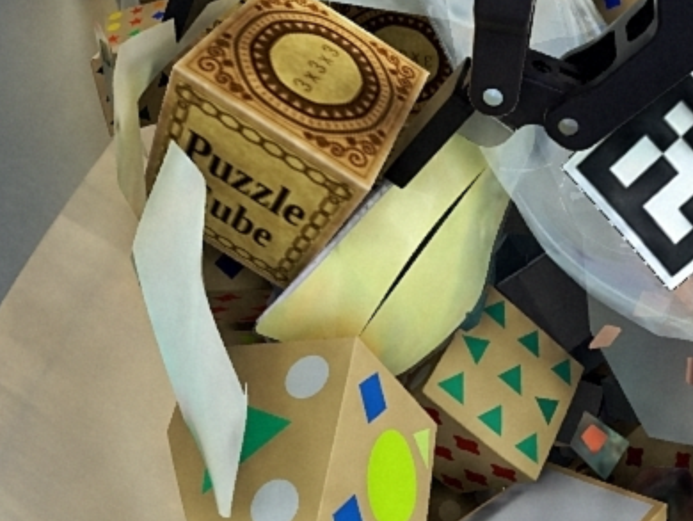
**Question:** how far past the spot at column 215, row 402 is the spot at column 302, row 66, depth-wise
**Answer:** Approximately 4.9 centimetres

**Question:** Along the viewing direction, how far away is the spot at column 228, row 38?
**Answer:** Approximately 14.3 centimetres

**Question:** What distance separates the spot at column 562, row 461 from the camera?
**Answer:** Approximately 23.2 centimetres

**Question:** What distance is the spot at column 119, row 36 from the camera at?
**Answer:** Approximately 21.2 centimetres

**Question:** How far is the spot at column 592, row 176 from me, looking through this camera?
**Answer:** Approximately 16.9 centimetres

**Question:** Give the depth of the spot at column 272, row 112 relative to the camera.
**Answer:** Approximately 13.7 centimetres

